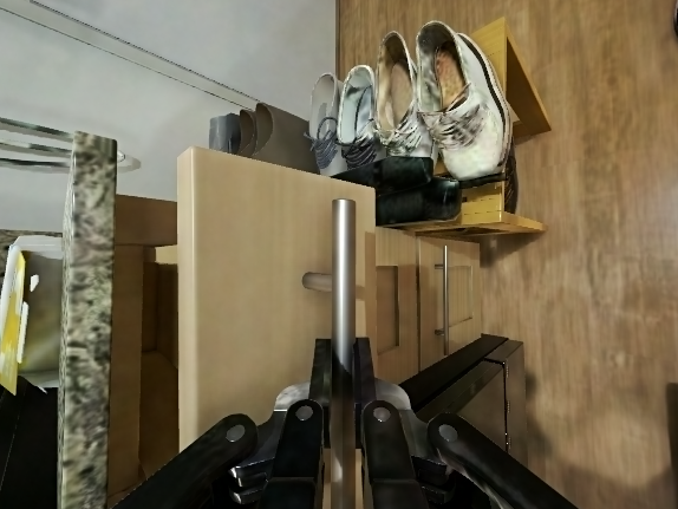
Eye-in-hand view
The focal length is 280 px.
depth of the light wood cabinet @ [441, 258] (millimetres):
550
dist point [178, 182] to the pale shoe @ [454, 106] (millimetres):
357
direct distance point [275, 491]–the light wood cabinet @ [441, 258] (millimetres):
535
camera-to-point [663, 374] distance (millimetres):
560
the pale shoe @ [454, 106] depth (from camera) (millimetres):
350
